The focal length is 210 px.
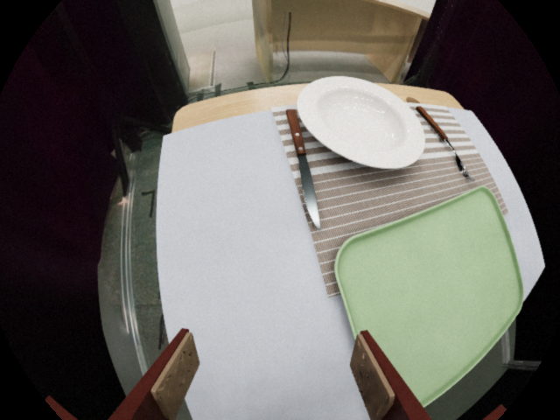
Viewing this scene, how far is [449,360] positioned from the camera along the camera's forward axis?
0.165 metres

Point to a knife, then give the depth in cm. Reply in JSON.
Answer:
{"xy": [311, 206], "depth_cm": 25.1}

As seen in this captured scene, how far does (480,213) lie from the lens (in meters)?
0.249

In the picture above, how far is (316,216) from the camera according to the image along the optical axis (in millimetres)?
246

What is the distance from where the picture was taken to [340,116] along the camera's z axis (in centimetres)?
31.5

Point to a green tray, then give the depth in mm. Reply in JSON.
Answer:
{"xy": [417, 297], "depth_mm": 206}

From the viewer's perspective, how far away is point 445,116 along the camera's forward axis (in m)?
0.351

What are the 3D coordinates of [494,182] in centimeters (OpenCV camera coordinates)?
(47.5, -6.1, 28.2)

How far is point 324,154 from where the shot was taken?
290 millimetres

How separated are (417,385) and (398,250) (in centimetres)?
19.2

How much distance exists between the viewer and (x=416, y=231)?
240mm

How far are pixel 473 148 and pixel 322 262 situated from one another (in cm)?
45.4

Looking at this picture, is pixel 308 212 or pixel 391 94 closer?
pixel 308 212

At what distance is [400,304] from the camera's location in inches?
8.04

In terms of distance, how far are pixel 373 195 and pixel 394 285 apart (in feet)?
0.401

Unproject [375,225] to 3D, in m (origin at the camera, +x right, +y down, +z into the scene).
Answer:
(0.123, 0.020, 0.247)

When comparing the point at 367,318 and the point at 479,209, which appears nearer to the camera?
the point at 367,318

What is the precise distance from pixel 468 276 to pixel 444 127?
0.320 metres

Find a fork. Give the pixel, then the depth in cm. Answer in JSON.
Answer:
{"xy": [440, 131], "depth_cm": 30.8}

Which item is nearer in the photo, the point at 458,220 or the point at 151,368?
the point at 151,368

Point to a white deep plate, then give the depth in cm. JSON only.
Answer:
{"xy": [360, 130], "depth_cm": 30.2}
